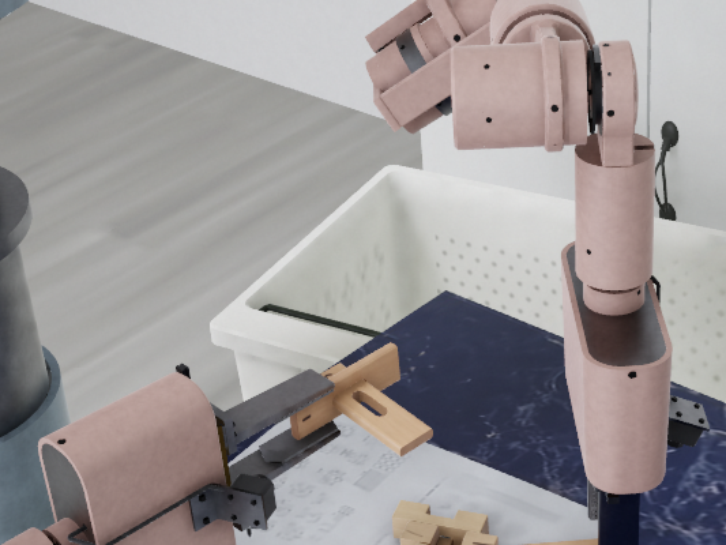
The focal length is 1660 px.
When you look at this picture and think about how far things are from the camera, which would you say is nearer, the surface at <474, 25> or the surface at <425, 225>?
The surface at <474, 25>
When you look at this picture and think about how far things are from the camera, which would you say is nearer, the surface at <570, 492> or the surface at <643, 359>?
The surface at <643, 359>
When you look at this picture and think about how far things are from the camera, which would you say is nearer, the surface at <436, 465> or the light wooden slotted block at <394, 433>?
The light wooden slotted block at <394, 433>
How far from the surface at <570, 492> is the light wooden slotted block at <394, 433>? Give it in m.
0.20 metres
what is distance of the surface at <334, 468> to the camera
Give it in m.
1.24 metres
